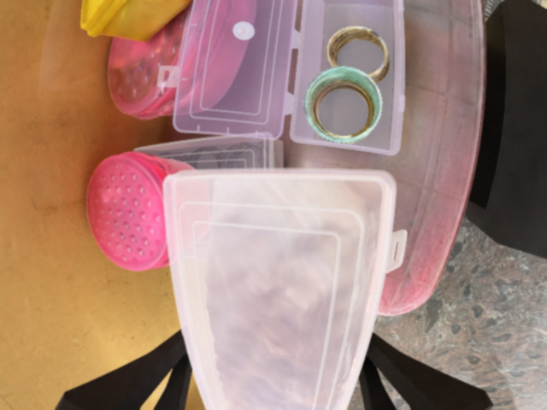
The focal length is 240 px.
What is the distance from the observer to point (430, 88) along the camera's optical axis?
214 mm

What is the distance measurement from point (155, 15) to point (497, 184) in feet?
1.969

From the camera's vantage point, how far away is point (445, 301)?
0.629m

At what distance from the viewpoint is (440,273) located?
247 mm

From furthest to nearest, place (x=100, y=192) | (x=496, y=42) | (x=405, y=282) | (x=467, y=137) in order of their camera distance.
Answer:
1. (x=496, y=42)
2. (x=405, y=282)
3. (x=100, y=192)
4. (x=467, y=137)

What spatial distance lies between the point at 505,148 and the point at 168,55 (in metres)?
0.578

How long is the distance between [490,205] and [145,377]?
1.854ft

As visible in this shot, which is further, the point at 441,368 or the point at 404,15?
the point at 441,368

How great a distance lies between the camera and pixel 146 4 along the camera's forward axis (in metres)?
0.142

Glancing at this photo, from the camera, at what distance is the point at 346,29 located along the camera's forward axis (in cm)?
20.4

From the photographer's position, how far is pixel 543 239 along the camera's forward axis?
0.300 m

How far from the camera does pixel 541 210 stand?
296 mm

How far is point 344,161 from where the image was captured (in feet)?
0.878

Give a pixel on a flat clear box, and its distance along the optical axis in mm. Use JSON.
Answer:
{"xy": [237, 242], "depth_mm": 77}

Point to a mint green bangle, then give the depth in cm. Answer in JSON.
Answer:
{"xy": [376, 121], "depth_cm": 17.9}

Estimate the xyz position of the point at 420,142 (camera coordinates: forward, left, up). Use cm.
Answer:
(23.0, -16.3, 6.9)

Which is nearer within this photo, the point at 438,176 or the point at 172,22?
the point at 172,22

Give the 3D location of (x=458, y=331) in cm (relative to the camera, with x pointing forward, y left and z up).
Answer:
(61.8, -66.6, -45.7)

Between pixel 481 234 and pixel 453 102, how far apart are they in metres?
0.589
